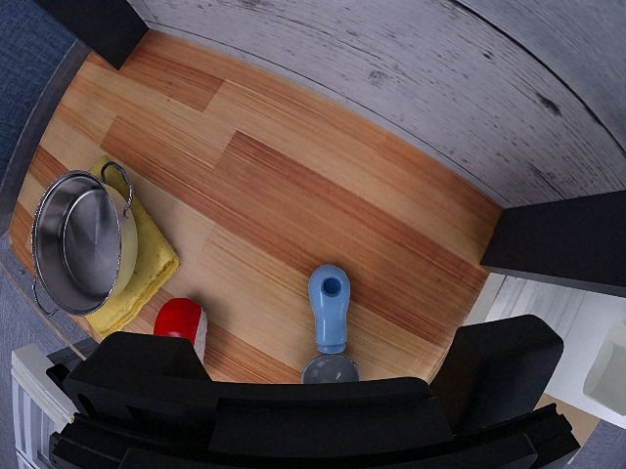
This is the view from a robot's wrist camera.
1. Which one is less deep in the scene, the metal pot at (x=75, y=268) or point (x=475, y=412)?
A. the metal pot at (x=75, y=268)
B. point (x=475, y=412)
B
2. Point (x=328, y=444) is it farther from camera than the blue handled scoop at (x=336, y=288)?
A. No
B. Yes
A
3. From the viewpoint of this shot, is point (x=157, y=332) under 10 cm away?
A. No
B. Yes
A
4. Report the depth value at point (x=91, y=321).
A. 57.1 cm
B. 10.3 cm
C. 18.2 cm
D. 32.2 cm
C
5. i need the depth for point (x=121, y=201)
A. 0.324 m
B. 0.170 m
B
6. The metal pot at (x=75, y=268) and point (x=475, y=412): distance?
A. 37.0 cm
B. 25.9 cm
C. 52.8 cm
B
